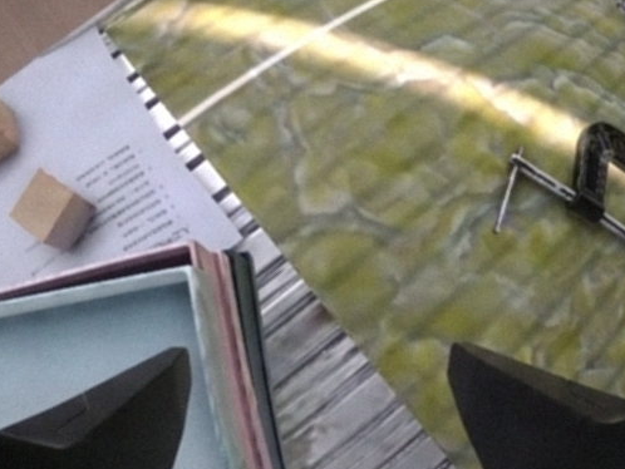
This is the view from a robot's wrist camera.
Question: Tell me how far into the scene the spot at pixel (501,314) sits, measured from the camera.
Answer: 38.2 cm.

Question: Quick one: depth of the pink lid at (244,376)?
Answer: 19.7 cm.

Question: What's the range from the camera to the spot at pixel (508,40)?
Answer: 44.2 cm.

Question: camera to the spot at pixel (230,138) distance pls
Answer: 39.3 cm.

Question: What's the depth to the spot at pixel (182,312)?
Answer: 15.1 cm.

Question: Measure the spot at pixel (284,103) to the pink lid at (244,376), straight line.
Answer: 28.2 cm.

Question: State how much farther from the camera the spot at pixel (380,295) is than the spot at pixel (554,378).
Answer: 30.3 cm.

